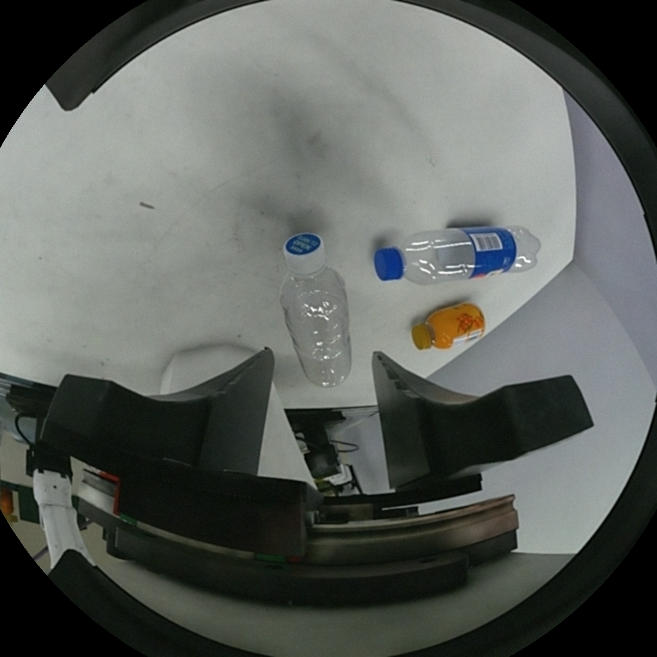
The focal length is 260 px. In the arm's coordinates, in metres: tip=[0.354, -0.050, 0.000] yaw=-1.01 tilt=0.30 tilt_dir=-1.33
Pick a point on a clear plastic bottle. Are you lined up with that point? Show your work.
Clear plastic bottle: pixel (327, 308)
Where the gripper would land: (292, 265)
Offset right in the picture: about 0.021 m
Offset up in the picture: about -0.037 m
Picture right, in the arm's axes = (cos(yaw), sin(yaw)) = (cos(-1.01), sin(-1.01)) = (0.532, -0.847)
Picture up, in the arm's axes = (-sin(yaw), cos(yaw)) = (0.847, 0.532)
Move = offset right * picture right + offset up * picture up = 0.021 * (0.532, -0.847) + (-0.037) * (0.847, 0.532) = (-0.020, -0.037) m
New position = tip + move = (0.354, -0.050) + (-0.020, -0.037) = (0.334, -0.087) m
Distance to move = sqrt((-0.020)^2 + (-0.037)^2) = 0.042 m
Lined up (within 0.02 m)? 0.042 >= 0.02, so no
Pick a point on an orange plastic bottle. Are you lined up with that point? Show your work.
Orange plastic bottle: pixel (457, 323)
Where the gripper would land: (292, 265)
Offset right in the picture: about 0.225 m
Offset up in the picture: about -0.168 m
Picture right, in the arm's axes = (cos(yaw), sin(yaw)) = (cos(-1.01), sin(-1.01)) = (0.532, -0.847)
Picture up, in the arm's axes = (-sin(yaw), cos(yaw)) = (0.847, 0.532)
Move = offset right * picture right + offset up * picture up = 0.225 * (0.532, -0.847) + (-0.168) * (0.847, 0.532) = (-0.023, -0.280) m
New position = tip + move = (0.354, -0.050) + (-0.023, -0.280) = (0.331, -0.330) m
Distance to move = sqrt((-0.023)^2 + (-0.280)^2) = 0.281 m
Lined up (within 0.02 m)? 0.281 >= 0.02, so no
